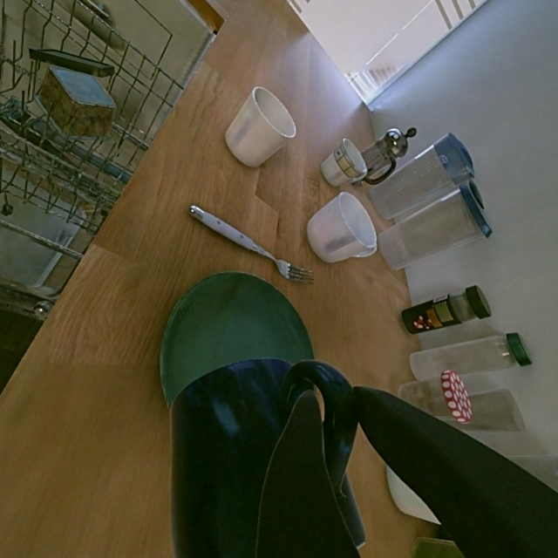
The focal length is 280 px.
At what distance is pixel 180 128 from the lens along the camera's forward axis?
1.251 feet

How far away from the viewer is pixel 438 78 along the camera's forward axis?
1.04m

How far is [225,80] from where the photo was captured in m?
0.51

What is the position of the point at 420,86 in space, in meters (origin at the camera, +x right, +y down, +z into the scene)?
(0.546, -0.741, 1.098)

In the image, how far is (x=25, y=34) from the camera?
641 millimetres

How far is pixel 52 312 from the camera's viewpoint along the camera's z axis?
21.1 cm

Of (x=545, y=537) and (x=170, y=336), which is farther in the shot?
(x=170, y=336)

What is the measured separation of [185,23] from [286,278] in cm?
60.0

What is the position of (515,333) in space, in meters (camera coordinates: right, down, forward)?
(0.403, 0.093, 0.485)

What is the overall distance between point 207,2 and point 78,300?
0.69 meters

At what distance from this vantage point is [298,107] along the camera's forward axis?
702 mm

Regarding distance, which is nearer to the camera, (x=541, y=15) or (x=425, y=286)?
(x=425, y=286)

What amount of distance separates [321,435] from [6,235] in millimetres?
1006

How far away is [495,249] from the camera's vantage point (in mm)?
633

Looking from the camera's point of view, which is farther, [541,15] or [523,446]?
[541,15]

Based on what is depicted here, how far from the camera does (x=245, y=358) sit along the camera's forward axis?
307 mm

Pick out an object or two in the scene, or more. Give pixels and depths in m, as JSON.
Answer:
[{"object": "clear bottle", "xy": [451, 357], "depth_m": 0.532}, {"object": "clear pitcher", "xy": [423, 185], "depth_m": 0.726}, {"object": "white cup", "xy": [263, 124], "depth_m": 0.389}]

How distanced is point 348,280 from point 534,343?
0.35 m
